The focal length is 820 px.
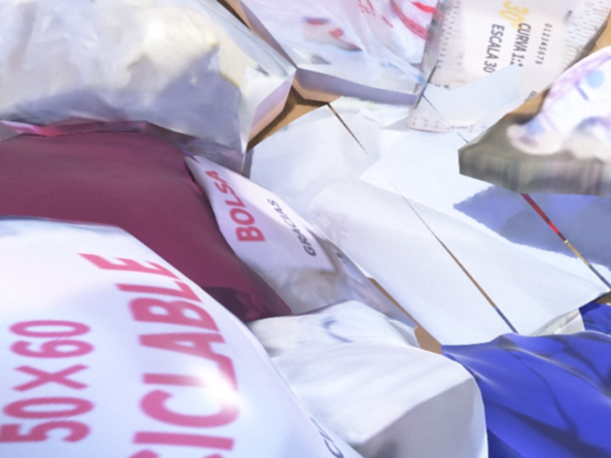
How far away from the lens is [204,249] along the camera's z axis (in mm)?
524

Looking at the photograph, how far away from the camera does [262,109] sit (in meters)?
0.746

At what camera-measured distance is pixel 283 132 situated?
2.493 ft

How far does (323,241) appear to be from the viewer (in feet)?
1.928

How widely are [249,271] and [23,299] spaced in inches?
7.63

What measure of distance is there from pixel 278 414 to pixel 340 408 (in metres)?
0.058

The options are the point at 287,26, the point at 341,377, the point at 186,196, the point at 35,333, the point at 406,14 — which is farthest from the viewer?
the point at 406,14

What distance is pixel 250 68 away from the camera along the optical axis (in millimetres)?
737

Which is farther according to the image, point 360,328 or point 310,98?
point 310,98

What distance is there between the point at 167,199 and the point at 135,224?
0.045 meters

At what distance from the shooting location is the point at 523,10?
0.881 metres

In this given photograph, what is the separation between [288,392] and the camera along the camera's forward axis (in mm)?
346

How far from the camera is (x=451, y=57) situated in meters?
0.831

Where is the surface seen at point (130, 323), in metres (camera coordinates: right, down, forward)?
(-0.074, 0.040, 0.345)

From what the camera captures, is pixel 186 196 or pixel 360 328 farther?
pixel 186 196

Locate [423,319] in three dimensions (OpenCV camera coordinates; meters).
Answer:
(0.081, 0.062, 0.564)

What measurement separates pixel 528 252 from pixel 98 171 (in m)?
0.331
